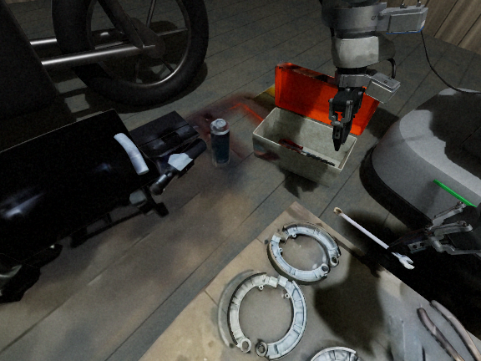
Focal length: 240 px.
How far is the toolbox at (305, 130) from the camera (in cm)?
82.6
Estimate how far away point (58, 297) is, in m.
0.618
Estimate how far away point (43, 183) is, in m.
0.584
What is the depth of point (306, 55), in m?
1.587
